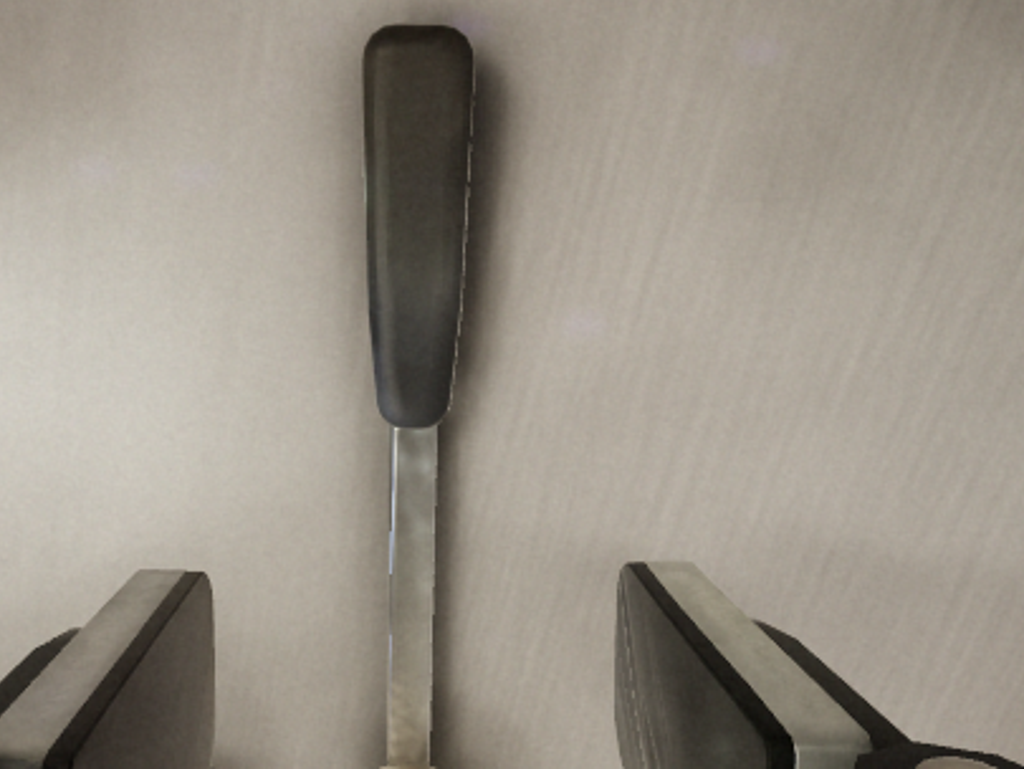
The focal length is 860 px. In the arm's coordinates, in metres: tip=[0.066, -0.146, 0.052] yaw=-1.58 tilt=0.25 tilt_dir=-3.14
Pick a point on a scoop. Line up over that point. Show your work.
Scoop: at (418, 279)
Going straight down, the gripper lands at: (406, 379)
Gap right in the image ≈ 0.003 m
Gap up in the image ≈ 0.020 m
Image right, in the arm's axes = (cos(yaw), sin(yaw)) = (cos(-1.58), sin(-1.58)) = (-0.009, -1.000)
Image up, in the arm's axes = (-sin(yaw), cos(yaw)) = (1.000, -0.009)
Move = gap right * image right + gap up * image up = 0.003 * (-0.009, -1.000) + 0.020 * (1.000, -0.009) = (0.020, -0.003) m
New position = tip + move = (0.066, -0.146) + (0.020, -0.003) = (0.086, -0.149) m
Distance to move = sqrt(0.020^2 + (-0.003)^2) = 0.02022 m
Already lined up (within 0.02 m)? 0.02022 >= 0.02, so no
